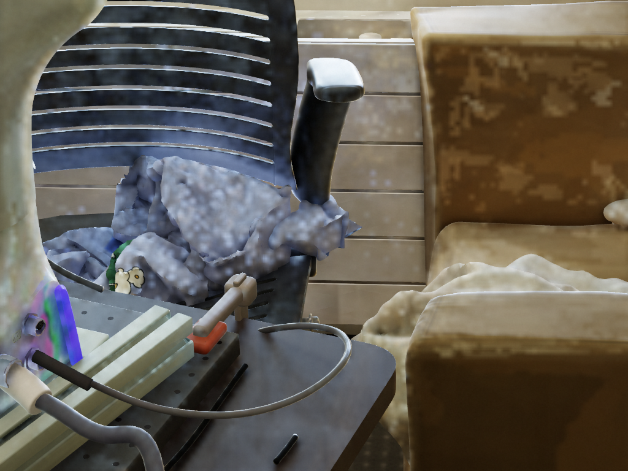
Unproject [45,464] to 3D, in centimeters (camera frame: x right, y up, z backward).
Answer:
(-19.7, -16.8, -133.9)

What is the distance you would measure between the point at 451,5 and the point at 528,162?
0.30 metres

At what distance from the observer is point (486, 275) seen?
194.3 cm

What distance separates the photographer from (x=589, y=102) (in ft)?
7.45

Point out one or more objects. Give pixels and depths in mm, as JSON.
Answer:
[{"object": "black chair", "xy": [309, 172], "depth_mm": 2167}]

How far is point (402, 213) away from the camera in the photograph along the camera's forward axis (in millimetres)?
2489

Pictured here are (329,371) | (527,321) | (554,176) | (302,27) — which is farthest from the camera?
(302,27)

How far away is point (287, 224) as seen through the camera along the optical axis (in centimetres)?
216.0

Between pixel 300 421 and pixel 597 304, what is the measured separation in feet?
1.32

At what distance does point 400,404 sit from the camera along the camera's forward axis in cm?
187.8

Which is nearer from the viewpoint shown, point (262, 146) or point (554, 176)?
point (262, 146)

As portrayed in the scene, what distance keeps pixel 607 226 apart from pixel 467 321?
2.201ft

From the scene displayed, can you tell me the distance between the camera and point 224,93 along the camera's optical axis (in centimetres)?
242.1

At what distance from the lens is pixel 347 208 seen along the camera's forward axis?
8.178 feet

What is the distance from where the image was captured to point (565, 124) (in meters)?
2.29

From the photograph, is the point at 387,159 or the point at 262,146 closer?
the point at 262,146

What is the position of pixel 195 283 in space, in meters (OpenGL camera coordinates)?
(-0.140, -0.057, -2.143)

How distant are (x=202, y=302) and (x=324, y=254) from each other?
0.530ft
